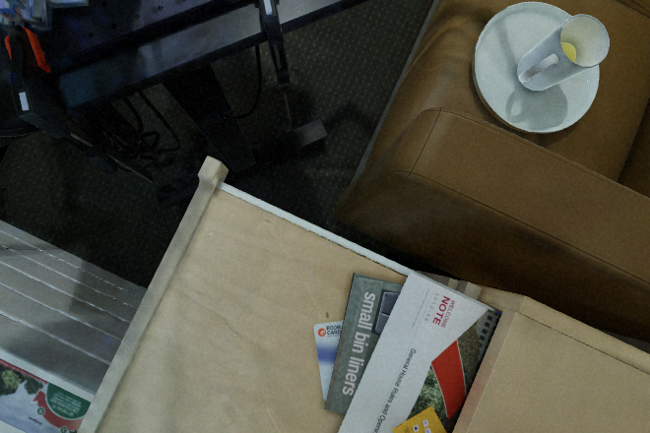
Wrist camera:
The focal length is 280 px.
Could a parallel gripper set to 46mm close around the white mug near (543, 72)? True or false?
False.
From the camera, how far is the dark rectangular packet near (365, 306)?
0.326m.
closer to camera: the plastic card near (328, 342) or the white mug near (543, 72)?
The plastic card.
